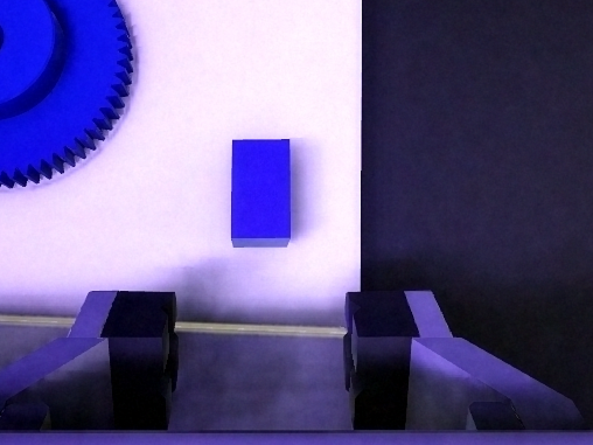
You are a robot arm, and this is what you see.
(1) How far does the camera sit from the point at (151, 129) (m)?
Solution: 0.177
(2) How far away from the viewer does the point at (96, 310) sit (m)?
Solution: 0.117
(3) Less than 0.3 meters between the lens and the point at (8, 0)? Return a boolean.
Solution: true
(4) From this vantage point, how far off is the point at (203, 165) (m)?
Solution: 0.177
